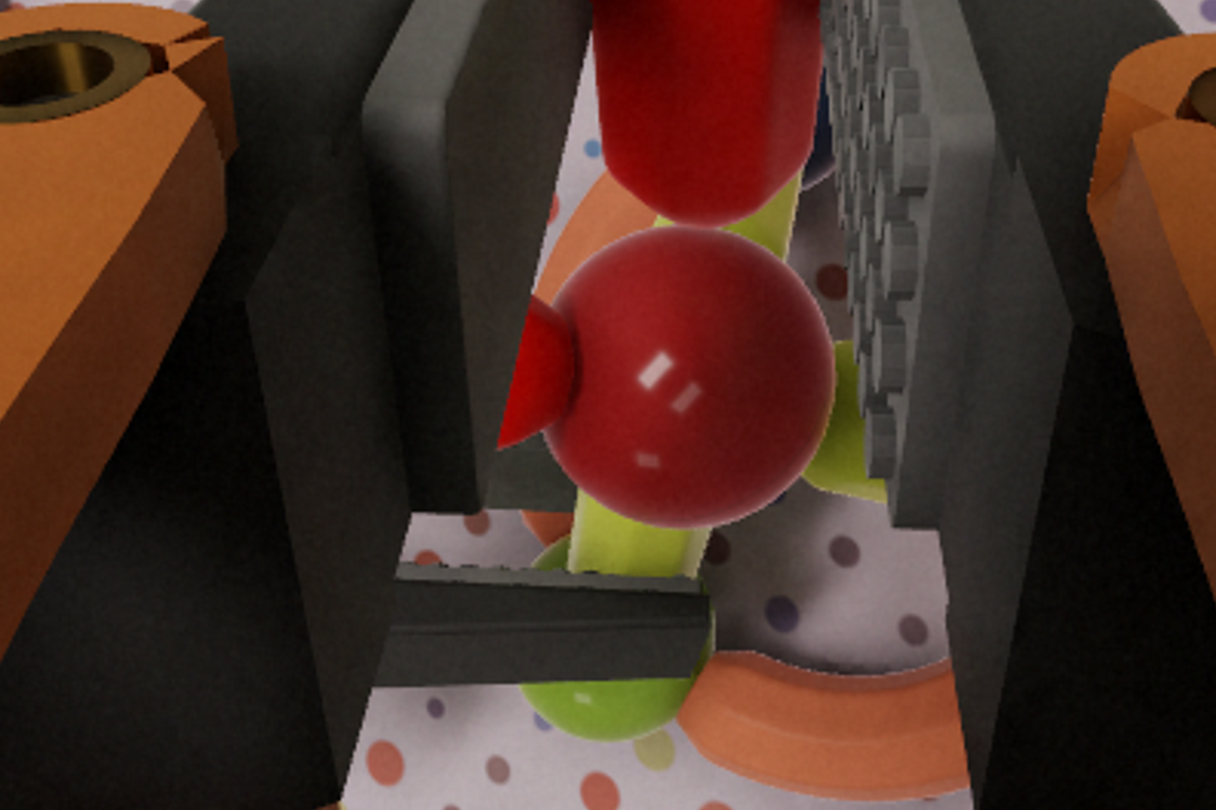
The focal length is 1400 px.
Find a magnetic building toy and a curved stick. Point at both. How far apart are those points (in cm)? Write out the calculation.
Magnetic building toy: pixel (750, 363), depth ≈ 14.6 cm
Curved stick: pixel (781, 747), depth ≈ 21.8 cm
Difference across the image ≈ 6.8 cm
Depth difference = 21.8 − 14.6 = 7.2 cm
Total distance = √(difference across the image² + depth difference²) = √(6.8² + 7.2²) = 9.9 cm
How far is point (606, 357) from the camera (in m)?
0.147
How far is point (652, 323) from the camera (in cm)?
14.6
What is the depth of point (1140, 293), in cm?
3.5
